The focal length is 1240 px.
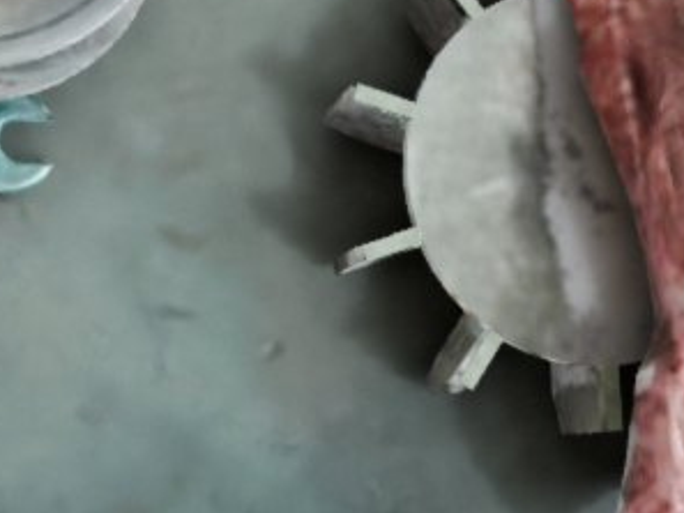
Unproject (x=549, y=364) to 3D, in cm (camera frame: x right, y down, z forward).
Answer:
(5.1, 2.7, 31.3)

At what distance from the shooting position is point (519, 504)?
305 millimetres

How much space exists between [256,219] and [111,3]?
7.0 cm

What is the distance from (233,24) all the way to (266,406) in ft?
0.305

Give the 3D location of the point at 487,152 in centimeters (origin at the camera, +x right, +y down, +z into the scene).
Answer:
(3.3, -2.3, 28.9)

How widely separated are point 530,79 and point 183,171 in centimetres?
8.4

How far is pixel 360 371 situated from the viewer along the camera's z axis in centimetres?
30.0

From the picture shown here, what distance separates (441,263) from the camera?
0.282 meters

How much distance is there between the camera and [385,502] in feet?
0.972

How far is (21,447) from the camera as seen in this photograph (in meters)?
0.276

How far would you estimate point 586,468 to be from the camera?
31.1cm

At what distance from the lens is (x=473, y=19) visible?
0.293 metres

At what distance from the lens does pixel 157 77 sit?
29.8 centimetres
